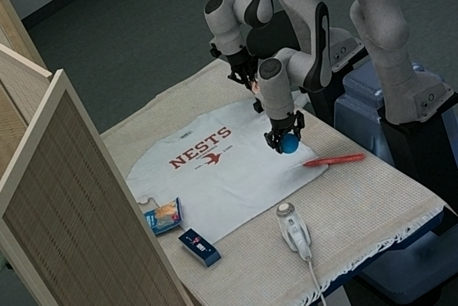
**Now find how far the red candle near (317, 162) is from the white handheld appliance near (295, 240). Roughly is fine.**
44 cm

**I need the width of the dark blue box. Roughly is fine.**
6 cm

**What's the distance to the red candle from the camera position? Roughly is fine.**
341 cm

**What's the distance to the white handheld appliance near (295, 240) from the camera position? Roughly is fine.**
305 cm

